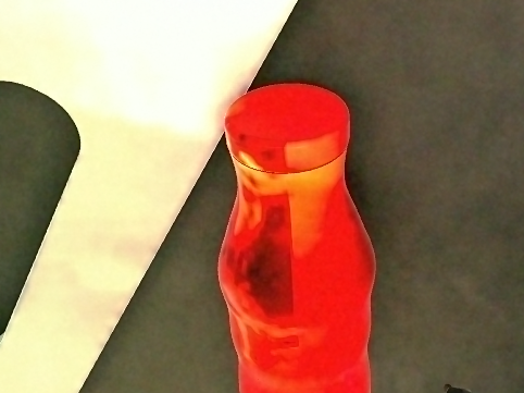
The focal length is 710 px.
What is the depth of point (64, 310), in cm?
16.0
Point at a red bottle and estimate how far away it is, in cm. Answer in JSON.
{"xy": [278, 237], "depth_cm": 12.1}
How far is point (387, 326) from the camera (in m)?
0.174
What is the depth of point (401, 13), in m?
0.123
